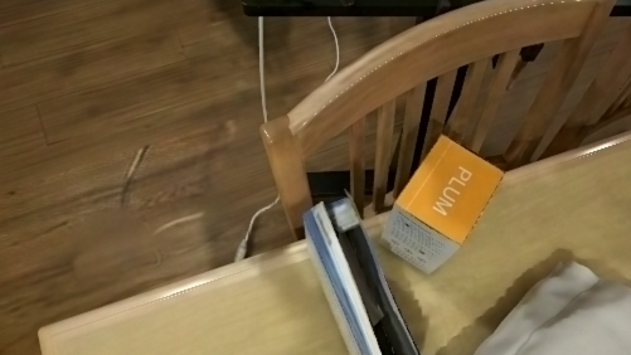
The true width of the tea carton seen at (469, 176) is 7.1 centimetres.
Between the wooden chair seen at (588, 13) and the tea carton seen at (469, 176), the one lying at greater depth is the wooden chair.
